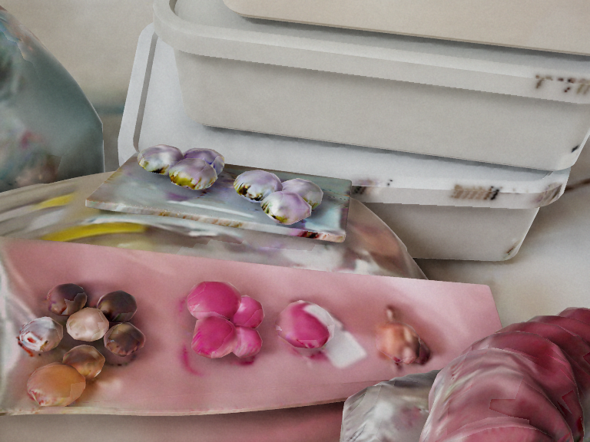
In camera coordinates, the purple hair clip pack at (x=171, y=189) has a depth of 347mm.
Measured in 3D, the distance from the purple hair clip pack at (x=171, y=189) to the spot at (x=8, y=374) is 102mm.
From the viewpoint of this photo, the spot at (x=44, y=247) is 296mm away.
The scene depth at the spot at (x=412, y=268) is 363mm.
